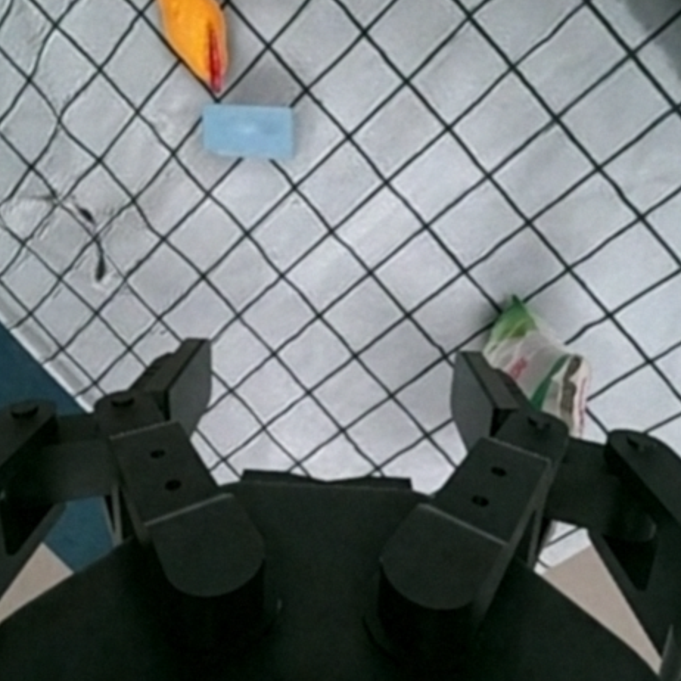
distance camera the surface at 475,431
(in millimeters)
132 millimeters from the camera.
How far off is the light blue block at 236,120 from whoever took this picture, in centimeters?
That's 24.9 centimeters.
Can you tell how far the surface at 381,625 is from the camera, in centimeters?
About 6.5 centimeters from the camera.
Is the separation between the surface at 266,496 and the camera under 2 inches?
no
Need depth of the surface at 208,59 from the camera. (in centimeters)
The camera is 26.8 centimeters from the surface at 208,59.
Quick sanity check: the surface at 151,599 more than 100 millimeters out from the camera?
no
